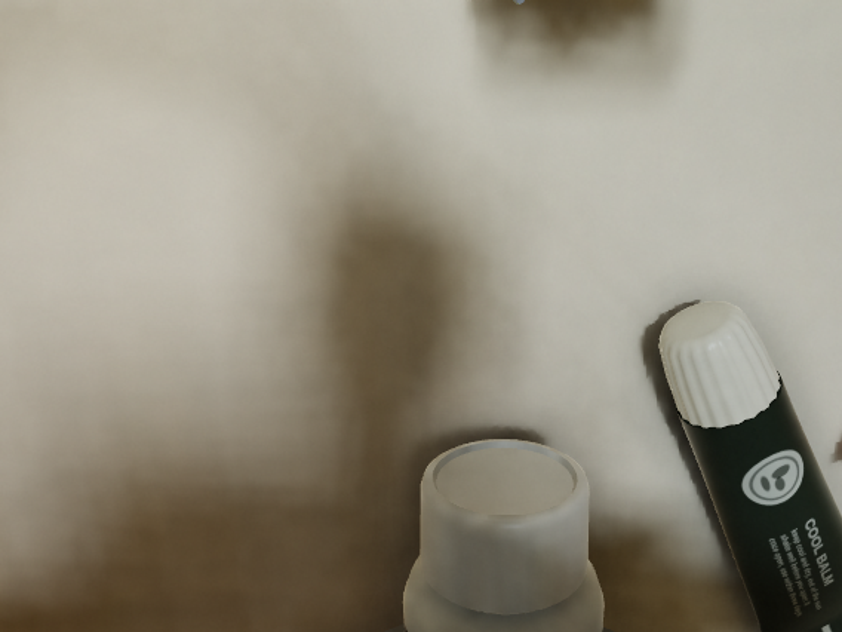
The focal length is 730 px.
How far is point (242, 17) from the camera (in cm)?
9.7
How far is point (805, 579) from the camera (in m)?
0.124
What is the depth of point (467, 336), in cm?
11.4
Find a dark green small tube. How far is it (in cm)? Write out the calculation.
Position in the image: (761, 525)
Edge pixels: (728, 543), (834, 500)
Apparent size = √((834 − 728)² + (543 − 500)²) = 114 px
Physical size ≈ 1.8 cm
Distance from the camera = focal length × physical size ÷ apparent size = 730 × 1.8 ÷ 114 = 11.5 cm
